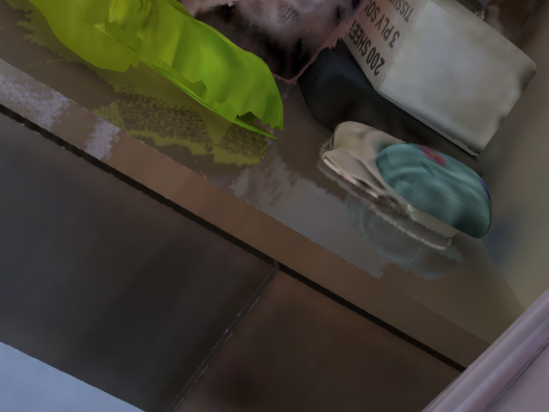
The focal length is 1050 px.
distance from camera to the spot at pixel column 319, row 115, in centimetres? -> approx. 71.6 cm
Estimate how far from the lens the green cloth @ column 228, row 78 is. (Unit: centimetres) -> approx. 55.5 cm
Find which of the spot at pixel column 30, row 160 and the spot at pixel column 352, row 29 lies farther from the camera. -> the spot at pixel column 352, row 29
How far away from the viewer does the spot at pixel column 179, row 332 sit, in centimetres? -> approx. 52.2 cm
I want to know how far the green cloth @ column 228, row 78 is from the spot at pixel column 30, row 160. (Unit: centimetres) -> approx. 12.6 cm
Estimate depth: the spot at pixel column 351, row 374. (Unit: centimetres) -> approx. 54.3 cm
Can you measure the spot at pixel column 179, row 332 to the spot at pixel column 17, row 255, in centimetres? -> approx. 8.7 cm
